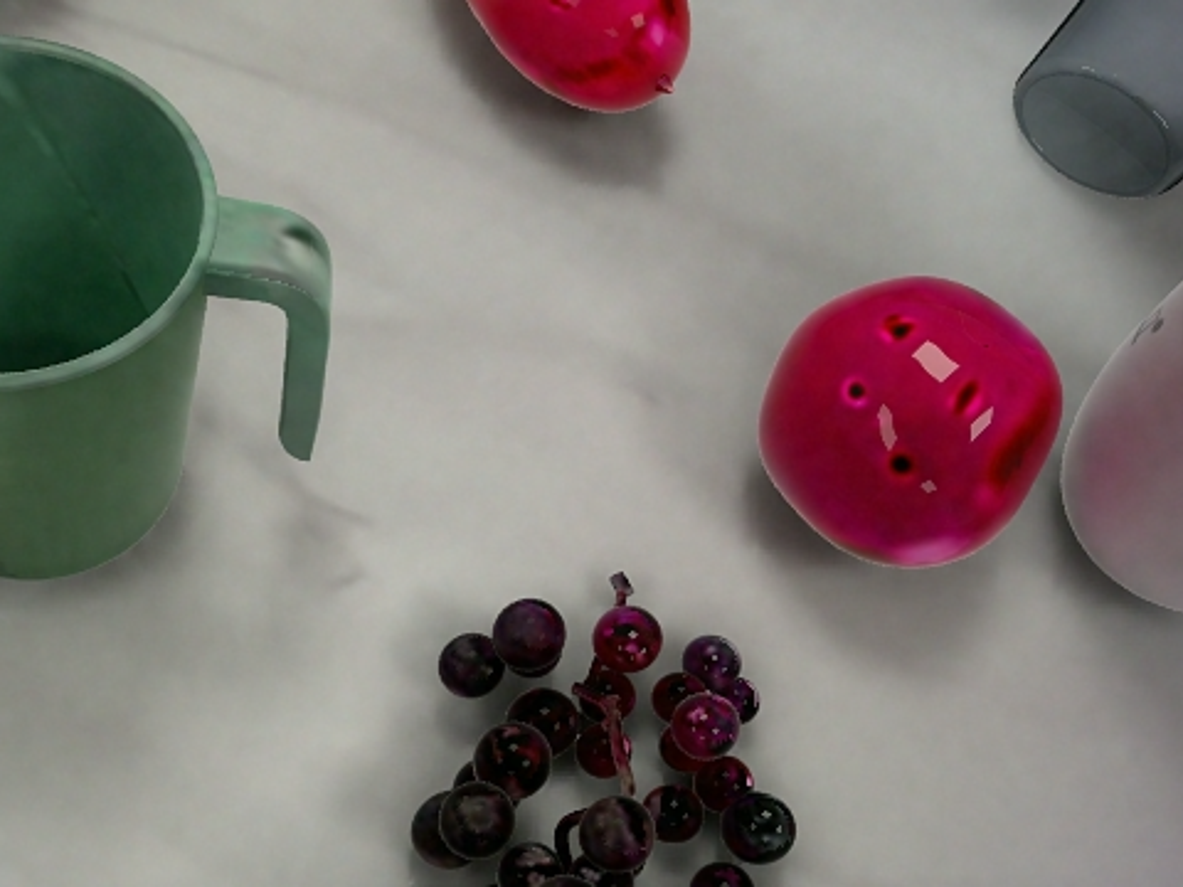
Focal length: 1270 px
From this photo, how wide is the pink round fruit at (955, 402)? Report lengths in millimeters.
74mm
